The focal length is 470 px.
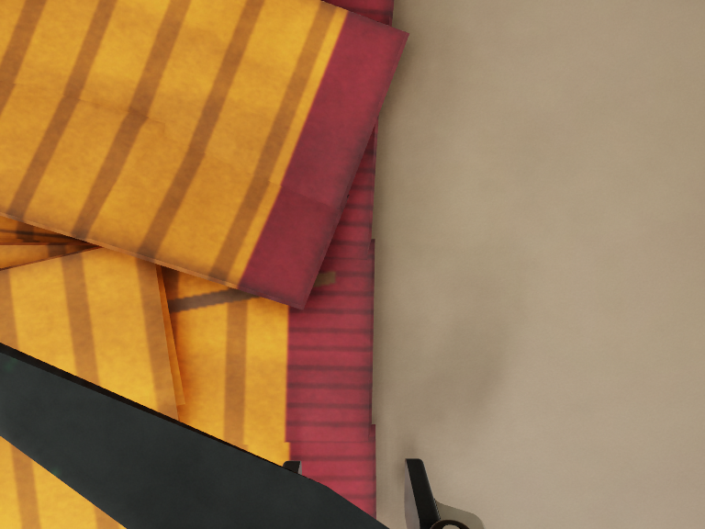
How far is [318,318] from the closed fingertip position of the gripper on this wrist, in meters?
0.060

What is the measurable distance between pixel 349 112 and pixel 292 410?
4.48 inches

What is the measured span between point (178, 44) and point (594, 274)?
0.181 meters

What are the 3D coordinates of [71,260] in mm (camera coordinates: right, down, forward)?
(-102, -1, 170)

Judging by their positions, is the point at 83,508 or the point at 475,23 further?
the point at 475,23

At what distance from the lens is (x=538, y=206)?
18.4cm

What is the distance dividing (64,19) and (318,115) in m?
0.103

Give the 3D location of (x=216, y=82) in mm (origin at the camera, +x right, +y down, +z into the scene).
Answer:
(-51, -68, 177)

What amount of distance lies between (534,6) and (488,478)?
0.607 feet

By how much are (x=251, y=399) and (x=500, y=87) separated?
0.155 m

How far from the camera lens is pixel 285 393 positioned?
0.580 feet

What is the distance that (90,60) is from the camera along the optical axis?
0.583 feet

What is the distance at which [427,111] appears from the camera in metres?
0.186

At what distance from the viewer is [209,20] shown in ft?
0.584

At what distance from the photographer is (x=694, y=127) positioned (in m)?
0.185

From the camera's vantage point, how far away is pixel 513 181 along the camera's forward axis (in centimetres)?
18.4

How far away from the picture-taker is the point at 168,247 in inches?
6.60

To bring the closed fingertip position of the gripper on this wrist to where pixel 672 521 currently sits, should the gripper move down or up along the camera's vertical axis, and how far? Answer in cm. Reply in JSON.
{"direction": "down", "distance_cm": 1.9}

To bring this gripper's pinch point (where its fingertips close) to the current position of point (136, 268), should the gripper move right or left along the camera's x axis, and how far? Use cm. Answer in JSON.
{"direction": "left", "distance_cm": 7.8}

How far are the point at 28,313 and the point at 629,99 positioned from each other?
24.0 cm

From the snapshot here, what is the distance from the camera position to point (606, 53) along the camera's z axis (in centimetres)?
18.6

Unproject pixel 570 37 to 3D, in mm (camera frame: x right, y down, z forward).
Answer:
(86, -90, 186)

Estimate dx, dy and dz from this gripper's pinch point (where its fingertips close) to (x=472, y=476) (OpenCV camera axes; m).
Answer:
(0.046, 0.003, 0.010)
